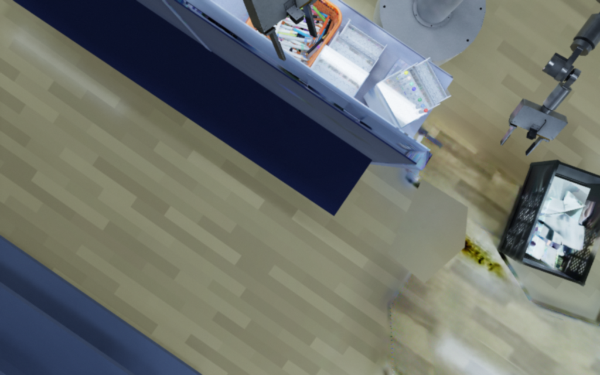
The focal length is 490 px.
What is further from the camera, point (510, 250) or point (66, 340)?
point (510, 250)

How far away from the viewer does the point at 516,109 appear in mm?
1720

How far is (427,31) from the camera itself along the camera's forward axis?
92.44 inches

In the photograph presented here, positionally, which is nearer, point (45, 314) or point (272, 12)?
point (272, 12)

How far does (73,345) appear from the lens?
89.03 inches

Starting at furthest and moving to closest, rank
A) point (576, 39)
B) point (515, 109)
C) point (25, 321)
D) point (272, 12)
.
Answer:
point (25, 321), point (515, 109), point (576, 39), point (272, 12)

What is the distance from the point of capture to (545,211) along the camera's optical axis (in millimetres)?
2448

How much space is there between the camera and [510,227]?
2648 mm

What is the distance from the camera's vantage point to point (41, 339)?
2261 mm

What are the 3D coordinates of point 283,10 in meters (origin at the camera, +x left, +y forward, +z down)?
(0.036, 1.087, -0.395)

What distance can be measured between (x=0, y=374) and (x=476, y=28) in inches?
98.07

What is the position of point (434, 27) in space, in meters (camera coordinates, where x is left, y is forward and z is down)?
(-0.644, 2.334, -0.767)

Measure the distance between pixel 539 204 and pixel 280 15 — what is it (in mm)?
1846

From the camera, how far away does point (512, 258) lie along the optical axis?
2466mm

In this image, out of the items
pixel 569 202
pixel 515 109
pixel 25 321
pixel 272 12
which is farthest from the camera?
pixel 569 202

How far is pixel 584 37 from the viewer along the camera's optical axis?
61.64 inches

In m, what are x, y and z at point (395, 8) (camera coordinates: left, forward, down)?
(-0.460, 2.343, -0.860)

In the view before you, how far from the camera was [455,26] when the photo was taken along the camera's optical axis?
2.345 m

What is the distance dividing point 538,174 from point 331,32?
5.046 ft

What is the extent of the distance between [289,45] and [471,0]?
46.52 inches

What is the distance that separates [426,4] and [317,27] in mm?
779

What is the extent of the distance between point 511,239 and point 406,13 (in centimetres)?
129.1

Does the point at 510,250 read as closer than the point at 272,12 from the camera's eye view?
No
